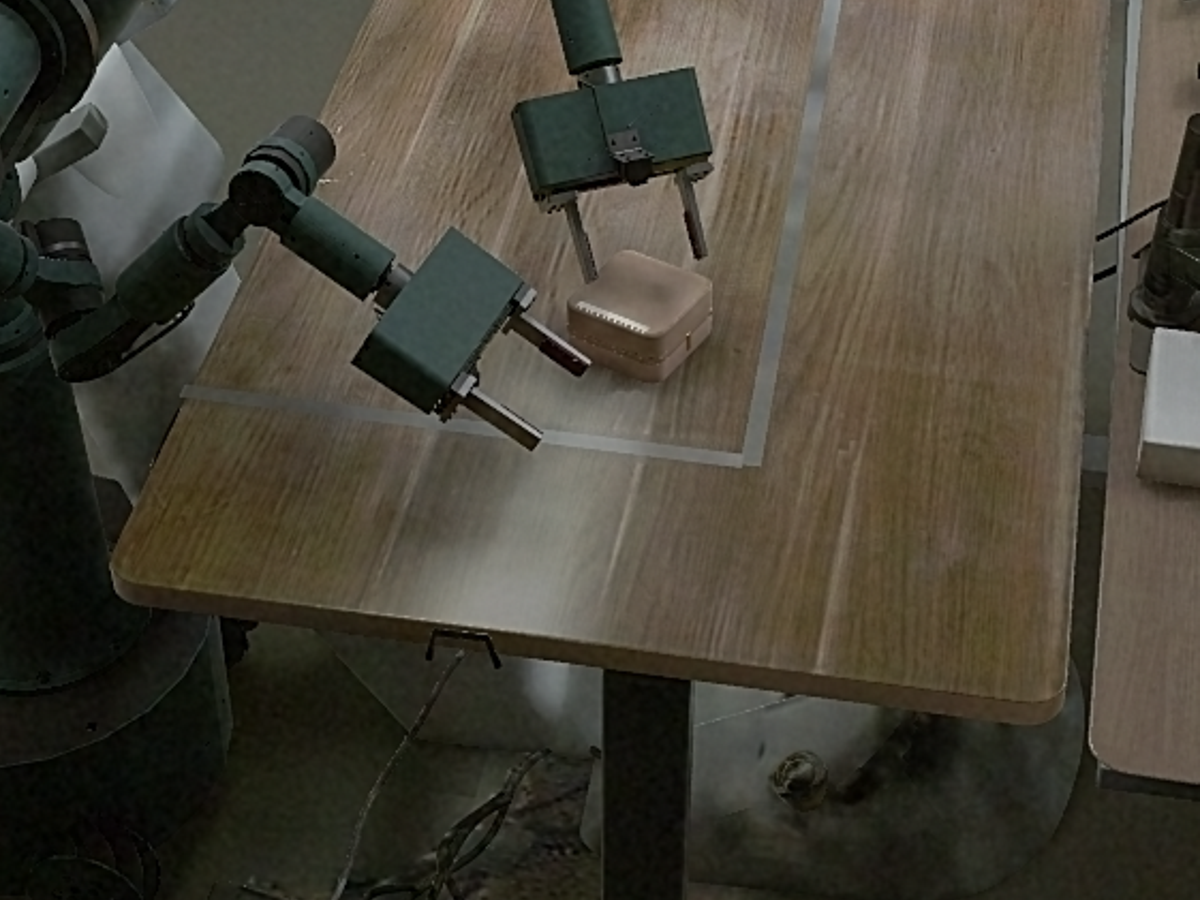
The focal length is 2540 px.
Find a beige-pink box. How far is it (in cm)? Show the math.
Pixel: (642, 313)
Opposite edges: (573, 292), (703, 339)
Apparent size = √((703 − 573)² + (339 − 292)²) = 138 px
True size ≈ 11.9 cm
Depth = focal length × true size / apparent size = 2540 × 11.9 / 138 = 219.0 cm
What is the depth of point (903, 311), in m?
2.17
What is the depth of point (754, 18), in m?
2.53
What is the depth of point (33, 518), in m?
2.62
